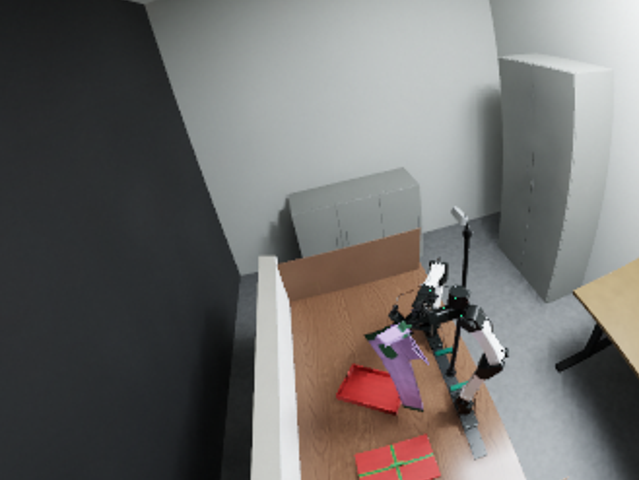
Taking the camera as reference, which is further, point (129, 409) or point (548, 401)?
point (548, 401)

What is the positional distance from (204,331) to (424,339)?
5.011 ft

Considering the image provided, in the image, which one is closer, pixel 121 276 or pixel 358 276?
pixel 121 276

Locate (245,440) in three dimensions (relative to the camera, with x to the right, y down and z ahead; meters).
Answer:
(-0.472, 1.442, 2.220)

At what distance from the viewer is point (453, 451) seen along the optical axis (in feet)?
4.21

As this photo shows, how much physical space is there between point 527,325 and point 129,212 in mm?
3011

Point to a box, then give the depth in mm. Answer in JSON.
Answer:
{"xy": [379, 391], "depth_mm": 1632}

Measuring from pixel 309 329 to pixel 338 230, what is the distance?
52.56 inches

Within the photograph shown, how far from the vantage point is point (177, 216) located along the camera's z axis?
93.96 inches

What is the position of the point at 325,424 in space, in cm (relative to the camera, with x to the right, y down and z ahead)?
(5.5, 87.4, 153.1)

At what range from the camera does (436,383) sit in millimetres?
1601

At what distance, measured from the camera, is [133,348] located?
4.705ft

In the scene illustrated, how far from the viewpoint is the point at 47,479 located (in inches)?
26.77

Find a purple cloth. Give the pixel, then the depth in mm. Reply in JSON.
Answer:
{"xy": [403, 344], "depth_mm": 1207}

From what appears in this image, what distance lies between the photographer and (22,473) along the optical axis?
0.59 metres

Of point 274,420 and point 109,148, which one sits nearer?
point 274,420

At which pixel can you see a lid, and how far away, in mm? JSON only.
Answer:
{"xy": [416, 457], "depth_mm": 1287}

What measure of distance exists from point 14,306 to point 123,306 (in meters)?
0.67

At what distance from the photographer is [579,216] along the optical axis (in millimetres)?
2194

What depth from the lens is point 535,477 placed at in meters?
1.57
